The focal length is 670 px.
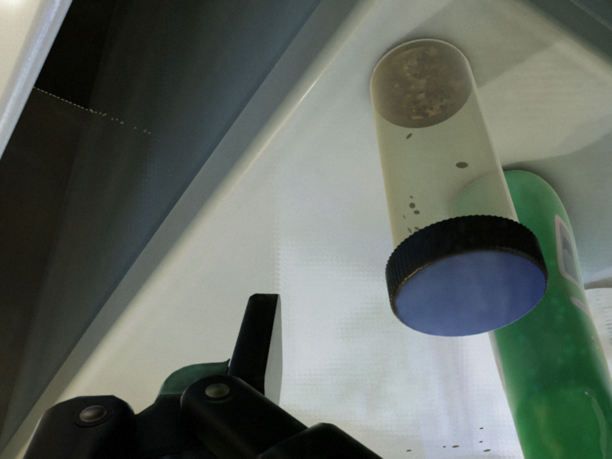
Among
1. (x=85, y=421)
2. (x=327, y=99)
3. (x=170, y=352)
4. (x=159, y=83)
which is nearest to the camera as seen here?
(x=85, y=421)

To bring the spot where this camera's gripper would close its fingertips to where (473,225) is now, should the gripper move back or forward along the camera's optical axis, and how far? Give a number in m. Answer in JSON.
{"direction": "forward", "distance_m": 0.023}

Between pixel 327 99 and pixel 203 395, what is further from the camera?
pixel 327 99

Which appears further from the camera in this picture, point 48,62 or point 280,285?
point 48,62

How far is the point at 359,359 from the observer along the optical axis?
0.45 metres

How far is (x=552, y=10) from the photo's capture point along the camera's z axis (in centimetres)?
26.3

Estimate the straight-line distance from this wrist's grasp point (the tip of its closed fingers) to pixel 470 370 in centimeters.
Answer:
32.3

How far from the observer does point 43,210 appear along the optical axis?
125.1 cm

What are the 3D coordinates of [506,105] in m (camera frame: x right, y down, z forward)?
(0.086, -0.053, 0.285)

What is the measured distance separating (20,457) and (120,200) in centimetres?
22.2

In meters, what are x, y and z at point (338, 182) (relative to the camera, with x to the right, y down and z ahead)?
(0.016, -0.022, 0.319)

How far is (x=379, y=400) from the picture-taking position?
49.9 cm

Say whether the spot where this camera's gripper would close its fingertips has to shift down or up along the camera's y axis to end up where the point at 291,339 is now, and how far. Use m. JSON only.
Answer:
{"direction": "down", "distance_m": 0.051}

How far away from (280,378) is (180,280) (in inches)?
9.04

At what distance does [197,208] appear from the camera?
34.2cm

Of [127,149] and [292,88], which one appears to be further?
[127,149]

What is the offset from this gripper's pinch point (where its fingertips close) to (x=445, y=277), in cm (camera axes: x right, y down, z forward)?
(0.3, -0.5, 2.7)

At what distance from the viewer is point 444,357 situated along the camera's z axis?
45.4 cm

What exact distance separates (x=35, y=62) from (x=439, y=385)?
0.39m

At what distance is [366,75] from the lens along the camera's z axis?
27.1 centimetres

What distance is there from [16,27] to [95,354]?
317 mm

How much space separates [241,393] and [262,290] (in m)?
0.28

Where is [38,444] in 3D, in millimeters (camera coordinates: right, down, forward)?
(-38, 31, 98)

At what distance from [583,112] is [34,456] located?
265 mm

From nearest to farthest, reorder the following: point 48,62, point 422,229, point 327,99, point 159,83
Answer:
point 422,229 → point 327,99 → point 159,83 → point 48,62

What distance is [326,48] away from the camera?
0.27 meters

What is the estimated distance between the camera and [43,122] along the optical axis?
1.37 m
